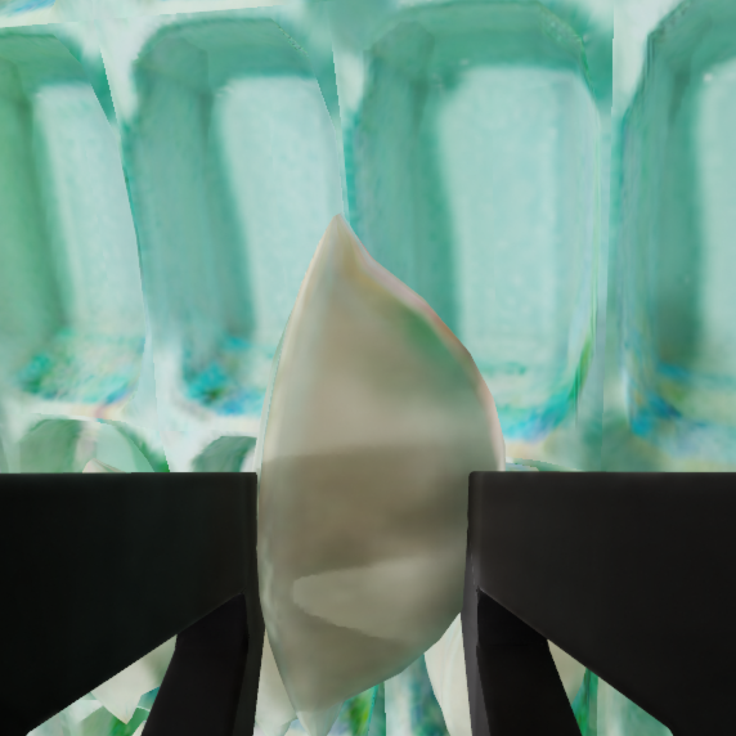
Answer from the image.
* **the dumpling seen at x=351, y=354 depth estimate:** 7.9cm
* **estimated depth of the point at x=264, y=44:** 13.4cm
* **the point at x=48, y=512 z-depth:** 3.7cm
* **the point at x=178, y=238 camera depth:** 14.9cm
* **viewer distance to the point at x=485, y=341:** 14.5cm
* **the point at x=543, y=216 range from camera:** 13.5cm
